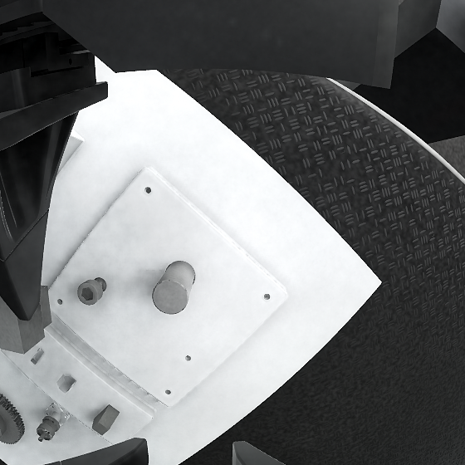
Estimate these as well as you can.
<question>Left of the end effector or right of it, where's the grey peg at 172,288?</question>
<answer>Left.</answer>
<question>how far forward must the claw go to be level with the small grey block at 109,412
Use m. Round it.</question>
<answer>~0.10 m.</answer>
<question>Current distance from fingertips to the small grey bolt at 94,292? Use m. Round it.</question>
<answer>~0.10 m.</answer>
<question>Out of the spot at 139,364 and the spot at 110,78, which is closer to the end effector?</question>
<answer>The spot at 139,364.</answer>
